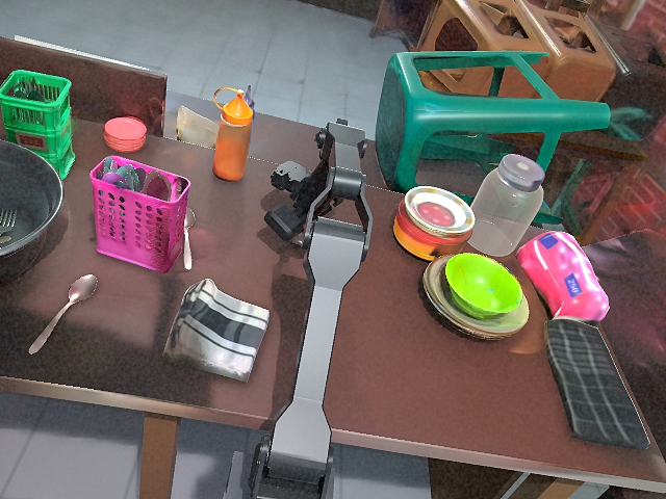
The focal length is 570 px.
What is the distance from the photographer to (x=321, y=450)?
0.648 m

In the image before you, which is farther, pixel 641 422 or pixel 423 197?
pixel 423 197

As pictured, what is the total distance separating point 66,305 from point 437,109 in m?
0.846

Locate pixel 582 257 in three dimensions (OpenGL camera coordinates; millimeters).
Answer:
(500, -16, -1136)

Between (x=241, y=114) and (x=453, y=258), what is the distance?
0.493 m

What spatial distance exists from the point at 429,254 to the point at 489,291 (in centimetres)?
13.6

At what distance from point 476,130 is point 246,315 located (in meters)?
0.685

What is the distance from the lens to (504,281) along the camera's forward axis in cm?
108.7

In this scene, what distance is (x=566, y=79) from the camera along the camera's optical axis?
92.18 inches

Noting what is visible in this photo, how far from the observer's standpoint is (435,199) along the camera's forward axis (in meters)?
1.191

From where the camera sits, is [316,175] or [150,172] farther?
[316,175]

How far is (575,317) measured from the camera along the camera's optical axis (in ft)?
3.615

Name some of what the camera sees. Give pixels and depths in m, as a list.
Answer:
- pink plastic basket [135,241]: 0.951 m
- green plastic stool [411,126]: 1.259 m
- steel spoon [88,282]: 0.910 m
- grey metal basin [42,190]: 0.937 m
- pink plastic package [552,267]: 1.159 m
- dark checked cloth [597,383]: 0.994 m

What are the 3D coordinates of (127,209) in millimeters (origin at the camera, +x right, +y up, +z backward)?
(-322, 63, -887)

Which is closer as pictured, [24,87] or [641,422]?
[641,422]

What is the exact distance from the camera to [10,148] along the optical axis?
0.946 metres

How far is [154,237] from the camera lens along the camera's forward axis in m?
0.915

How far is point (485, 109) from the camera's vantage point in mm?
1251
